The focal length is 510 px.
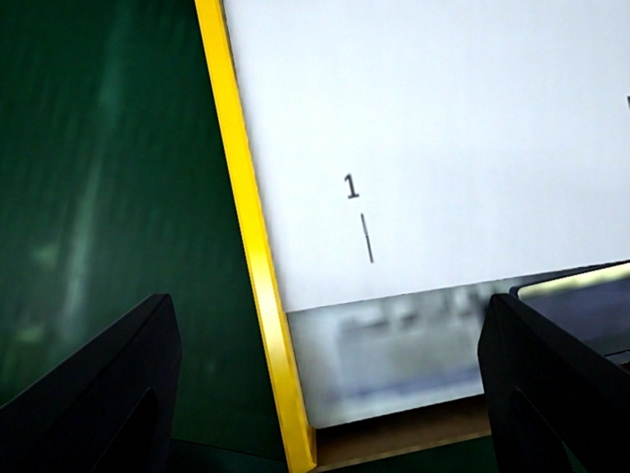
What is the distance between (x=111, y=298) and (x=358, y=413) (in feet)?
0.32

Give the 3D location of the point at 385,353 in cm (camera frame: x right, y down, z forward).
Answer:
(2.1, 3.4, 14.7)

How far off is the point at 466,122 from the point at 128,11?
0.13 meters

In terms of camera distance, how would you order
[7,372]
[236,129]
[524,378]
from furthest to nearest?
[7,372] > [236,129] > [524,378]

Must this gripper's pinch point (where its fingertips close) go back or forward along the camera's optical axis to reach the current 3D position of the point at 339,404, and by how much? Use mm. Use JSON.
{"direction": "forward", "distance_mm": 60}

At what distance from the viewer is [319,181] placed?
141 millimetres

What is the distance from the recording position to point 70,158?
0.610 ft

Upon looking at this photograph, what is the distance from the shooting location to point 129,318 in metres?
0.07

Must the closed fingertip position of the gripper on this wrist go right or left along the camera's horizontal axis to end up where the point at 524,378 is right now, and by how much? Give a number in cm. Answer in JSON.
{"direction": "right", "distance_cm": 2.6}

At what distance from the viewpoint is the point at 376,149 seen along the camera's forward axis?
0.465 feet

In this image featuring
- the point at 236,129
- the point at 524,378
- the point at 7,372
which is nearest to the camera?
the point at 524,378

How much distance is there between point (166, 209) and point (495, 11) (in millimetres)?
126

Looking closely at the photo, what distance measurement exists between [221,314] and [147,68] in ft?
0.31

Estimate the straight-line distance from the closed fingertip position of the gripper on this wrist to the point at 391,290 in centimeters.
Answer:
5.7

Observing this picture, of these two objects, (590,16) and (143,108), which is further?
(143,108)

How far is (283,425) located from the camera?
0.13m

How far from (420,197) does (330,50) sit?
1.92 inches

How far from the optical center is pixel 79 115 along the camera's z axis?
0.614 feet

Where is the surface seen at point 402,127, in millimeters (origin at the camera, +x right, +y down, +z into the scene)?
(25, -31, 142)

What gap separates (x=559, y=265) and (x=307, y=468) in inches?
3.45

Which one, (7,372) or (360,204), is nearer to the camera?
(360,204)

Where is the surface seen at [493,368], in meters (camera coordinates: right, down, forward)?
(0.029, 0.021, 0.081)

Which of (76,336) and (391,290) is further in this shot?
(76,336)

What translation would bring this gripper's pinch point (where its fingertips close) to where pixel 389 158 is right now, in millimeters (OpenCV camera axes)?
(18, -36, 56)

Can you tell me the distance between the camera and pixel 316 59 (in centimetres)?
14.3

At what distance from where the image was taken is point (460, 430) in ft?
0.45

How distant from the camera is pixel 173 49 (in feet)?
0.62
